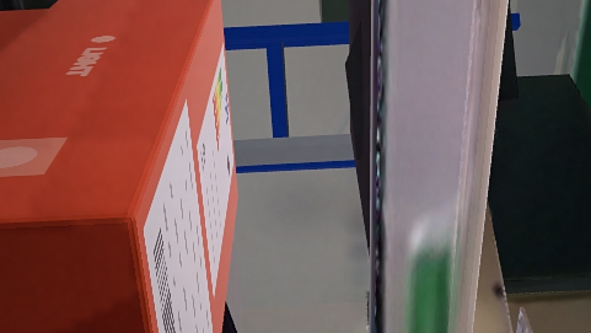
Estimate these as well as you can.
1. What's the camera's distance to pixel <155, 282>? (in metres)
About 0.15 meters from the camera.
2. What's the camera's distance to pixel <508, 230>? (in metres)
About 1.15 meters from the camera.
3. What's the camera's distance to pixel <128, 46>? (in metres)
About 0.22 meters from the camera.
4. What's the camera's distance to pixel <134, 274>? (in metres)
About 0.13 meters from the camera.
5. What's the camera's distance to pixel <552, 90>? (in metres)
About 1.21 meters from the camera.
